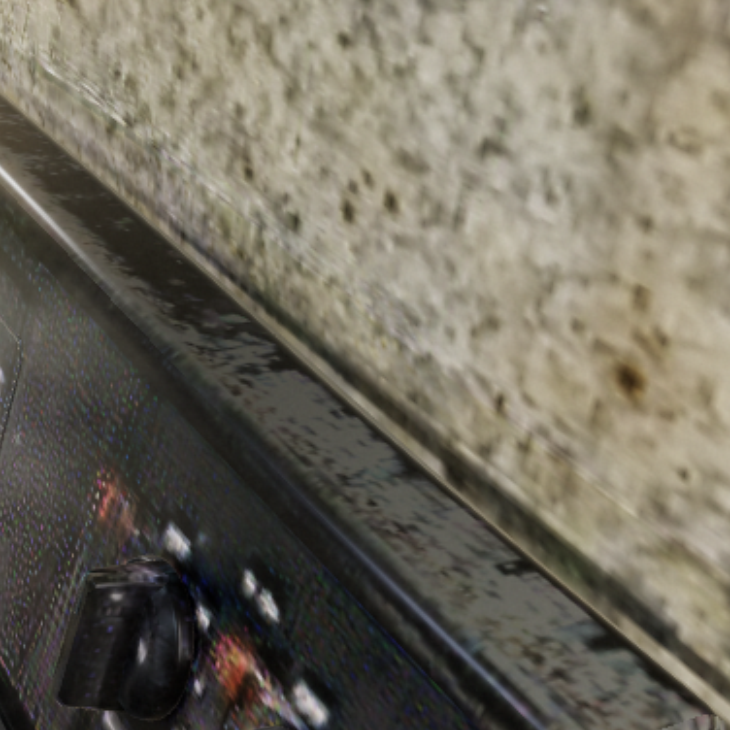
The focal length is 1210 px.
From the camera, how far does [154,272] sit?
1.277 feet

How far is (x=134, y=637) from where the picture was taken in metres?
0.316

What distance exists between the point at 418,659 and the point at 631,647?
44mm

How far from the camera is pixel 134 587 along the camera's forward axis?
12.26 inches

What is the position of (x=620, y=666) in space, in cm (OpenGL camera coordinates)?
(5.1, -6.0, -23.7)

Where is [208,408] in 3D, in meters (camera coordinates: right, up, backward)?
(-0.041, -0.012, -0.322)

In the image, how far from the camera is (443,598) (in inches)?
9.86

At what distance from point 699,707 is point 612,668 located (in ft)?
0.060

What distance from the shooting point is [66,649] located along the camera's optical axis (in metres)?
0.313

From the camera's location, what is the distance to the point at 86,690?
0.317 m

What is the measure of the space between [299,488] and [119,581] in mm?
58

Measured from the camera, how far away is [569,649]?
0.787ft

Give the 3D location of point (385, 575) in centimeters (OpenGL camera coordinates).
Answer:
(0.4, -4.6, -26.0)

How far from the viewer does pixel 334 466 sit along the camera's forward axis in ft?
0.969

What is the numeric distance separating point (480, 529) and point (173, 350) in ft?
0.366

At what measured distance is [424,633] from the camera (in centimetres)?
24.6
